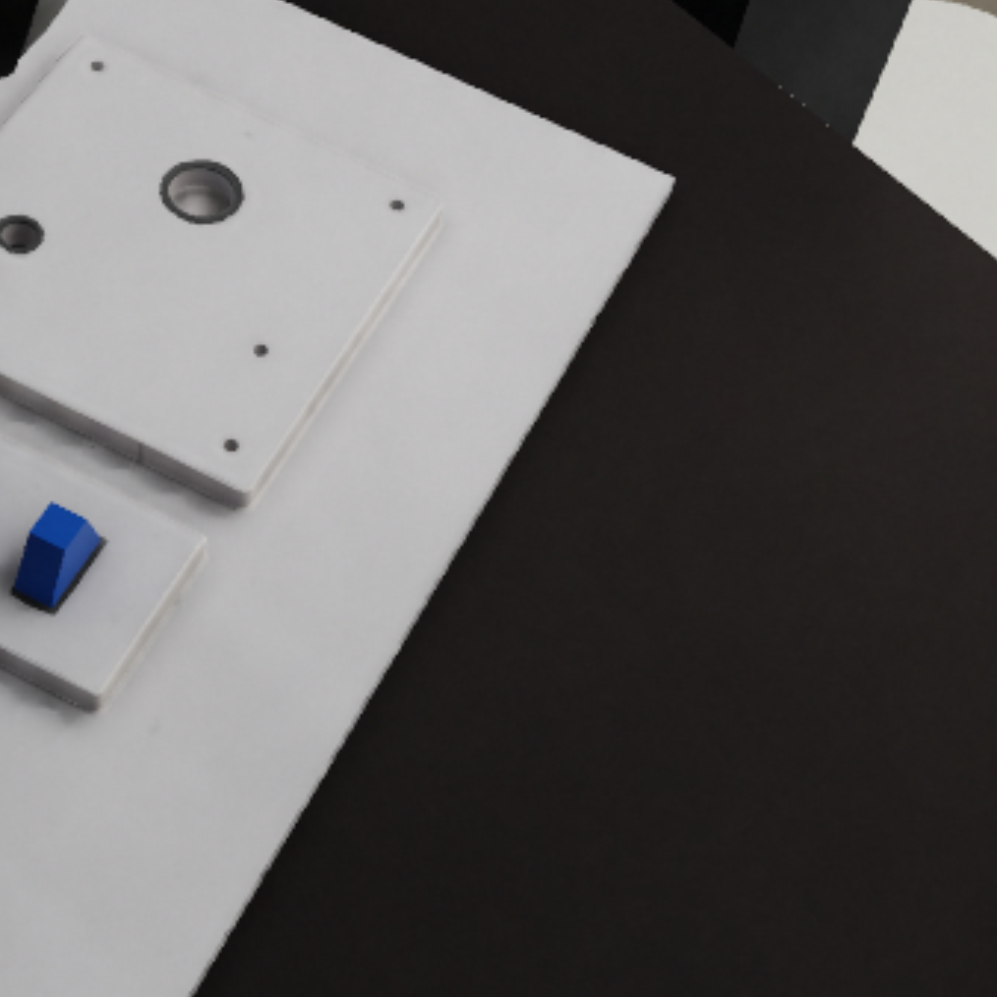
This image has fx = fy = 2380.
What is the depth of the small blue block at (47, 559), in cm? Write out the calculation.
Actual span ≈ 2.2 cm
Endpoints: (24, 595), (77, 516)
Span in pixels = sqrt((77 - 24)^2 + (595 - 516)^2) = 95 px
Distance = focal length * actual span / span in pixels = 2380 * 2.2 / 95 = 55.1 cm
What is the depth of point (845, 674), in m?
0.575
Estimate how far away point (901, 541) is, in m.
0.600
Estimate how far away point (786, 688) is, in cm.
57.1
